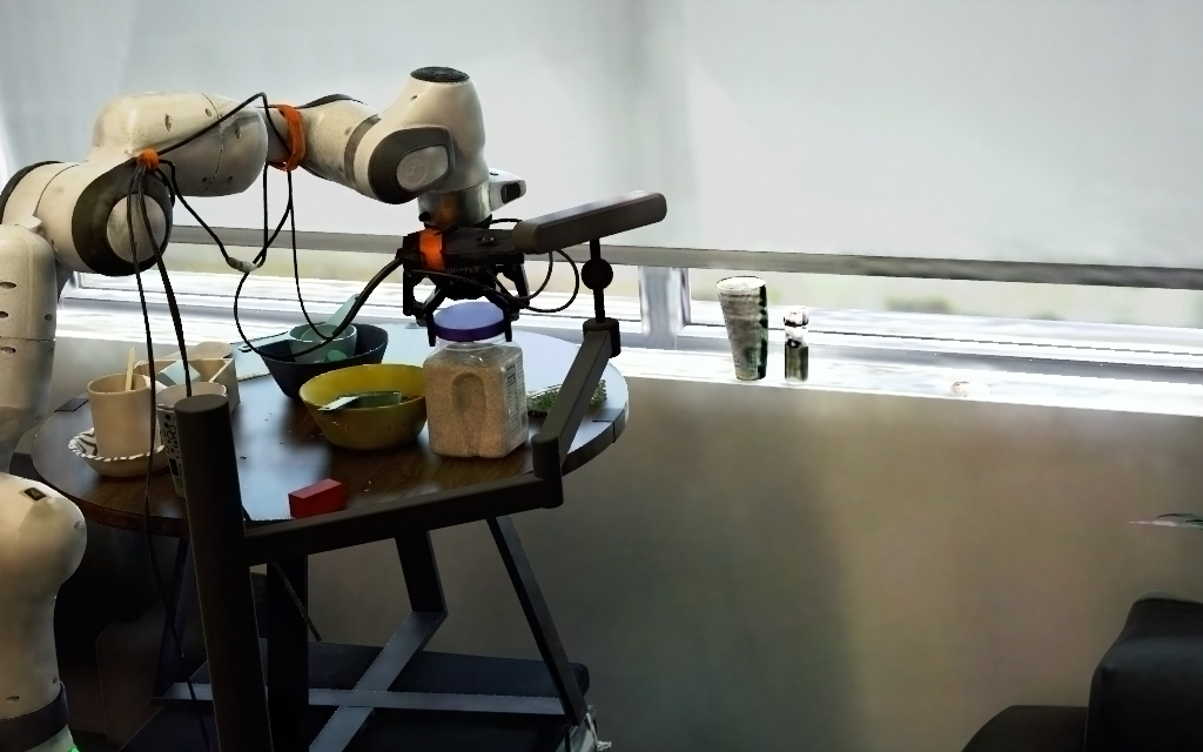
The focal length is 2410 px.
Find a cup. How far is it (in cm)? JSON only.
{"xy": [745, 303], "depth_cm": 365.9}
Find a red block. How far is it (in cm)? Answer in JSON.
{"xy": [300, 502], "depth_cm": 275.4}
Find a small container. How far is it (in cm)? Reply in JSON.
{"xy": [792, 363], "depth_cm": 367.6}
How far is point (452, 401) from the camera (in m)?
2.898
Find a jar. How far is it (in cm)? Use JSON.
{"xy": [461, 411], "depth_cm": 290.8}
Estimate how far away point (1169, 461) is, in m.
3.481
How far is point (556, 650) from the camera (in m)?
3.166
